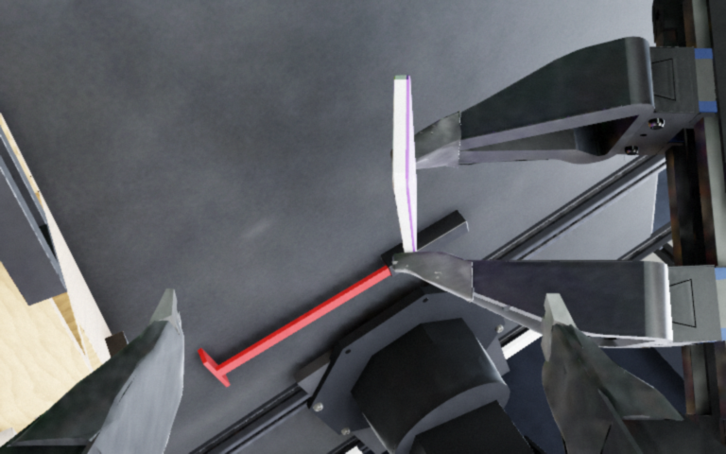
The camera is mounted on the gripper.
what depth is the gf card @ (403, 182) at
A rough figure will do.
14 centimetres.

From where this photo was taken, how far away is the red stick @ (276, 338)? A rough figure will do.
54 centimetres.

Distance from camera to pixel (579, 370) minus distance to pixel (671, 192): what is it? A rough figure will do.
-12 centimetres.

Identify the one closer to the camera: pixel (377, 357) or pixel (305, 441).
Pixel (377, 357).

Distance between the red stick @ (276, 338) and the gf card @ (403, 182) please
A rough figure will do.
42 centimetres.

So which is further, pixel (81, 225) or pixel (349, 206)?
Pixel (349, 206).

